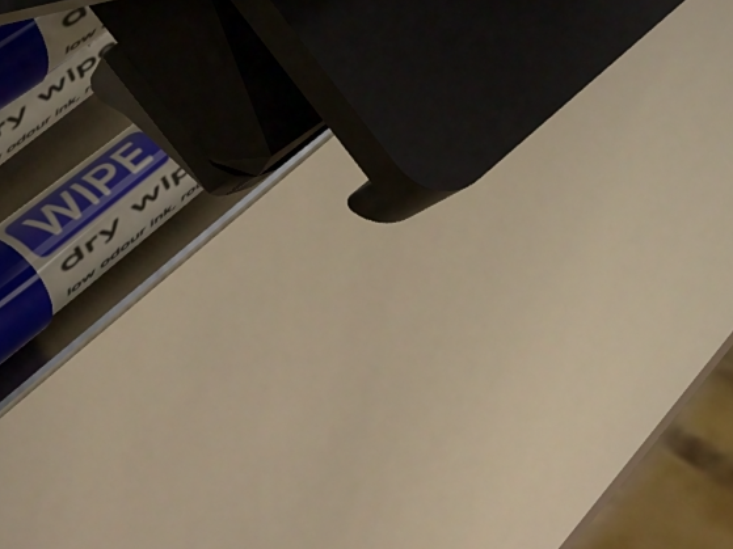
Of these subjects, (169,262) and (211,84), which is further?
(169,262)

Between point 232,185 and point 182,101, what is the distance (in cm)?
1.1

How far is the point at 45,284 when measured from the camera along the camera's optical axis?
29.1 centimetres

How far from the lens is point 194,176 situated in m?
0.19

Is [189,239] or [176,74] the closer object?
[176,74]

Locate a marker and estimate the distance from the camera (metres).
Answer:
[89, 203], 0.299 metres

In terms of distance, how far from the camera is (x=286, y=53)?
0.16 m

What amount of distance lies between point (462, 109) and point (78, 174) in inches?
6.04

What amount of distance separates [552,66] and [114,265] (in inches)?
6.31

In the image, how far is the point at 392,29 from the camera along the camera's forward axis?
0.16 metres

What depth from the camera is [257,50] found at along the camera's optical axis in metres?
0.17

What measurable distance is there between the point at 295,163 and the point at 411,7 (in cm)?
16.2

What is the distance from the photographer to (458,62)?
6.43 inches

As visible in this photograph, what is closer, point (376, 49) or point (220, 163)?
point (376, 49)

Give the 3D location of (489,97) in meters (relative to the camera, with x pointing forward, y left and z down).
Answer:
(0.164, -0.012, -0.017)

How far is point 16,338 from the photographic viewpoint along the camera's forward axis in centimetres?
28.8

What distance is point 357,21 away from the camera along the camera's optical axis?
160 mm

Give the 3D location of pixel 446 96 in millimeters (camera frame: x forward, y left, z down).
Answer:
(162, -7, -16)
